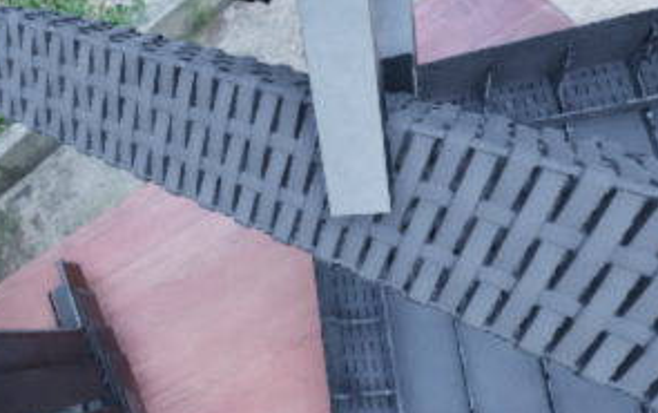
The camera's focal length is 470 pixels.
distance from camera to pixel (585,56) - 0.558 metres
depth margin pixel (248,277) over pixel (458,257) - 0.371 metres
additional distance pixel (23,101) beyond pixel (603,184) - 0.063 metres
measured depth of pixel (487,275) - 0.162 metres
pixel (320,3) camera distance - 0.146 metres
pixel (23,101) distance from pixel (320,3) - 0.159 metres
